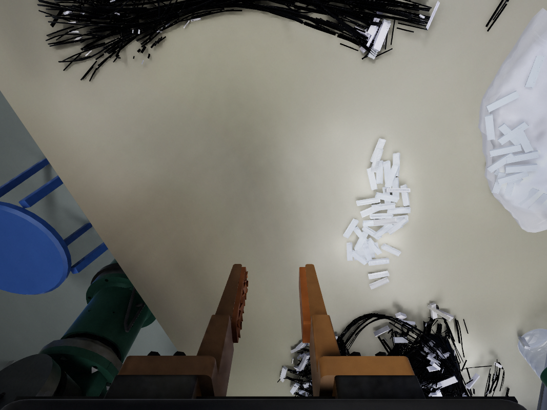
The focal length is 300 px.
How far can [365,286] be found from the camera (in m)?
0.47

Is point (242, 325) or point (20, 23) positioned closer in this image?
point (20, 23)

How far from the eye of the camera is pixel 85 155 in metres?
0.39

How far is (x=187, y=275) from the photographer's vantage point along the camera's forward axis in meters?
0.47

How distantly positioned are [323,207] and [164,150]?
0.727ft

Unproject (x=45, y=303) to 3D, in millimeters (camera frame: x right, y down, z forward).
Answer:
(-1145, 495, 1540)

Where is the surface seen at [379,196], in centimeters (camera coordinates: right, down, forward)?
(14.1, -1.1, 39.0)

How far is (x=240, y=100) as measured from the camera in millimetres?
351

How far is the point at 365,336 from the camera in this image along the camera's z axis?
527mm

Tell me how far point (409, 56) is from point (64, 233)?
1.50 meters

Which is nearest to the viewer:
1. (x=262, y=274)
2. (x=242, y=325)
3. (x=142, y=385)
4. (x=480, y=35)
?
(x=142, y=385)

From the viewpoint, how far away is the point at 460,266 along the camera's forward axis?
1.475 ft

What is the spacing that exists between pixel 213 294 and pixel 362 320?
0.847 feet

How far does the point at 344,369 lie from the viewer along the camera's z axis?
8.5cm

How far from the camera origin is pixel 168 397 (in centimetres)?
8.0

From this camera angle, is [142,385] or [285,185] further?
[285,185]

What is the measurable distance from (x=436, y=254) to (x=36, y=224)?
90.9cm
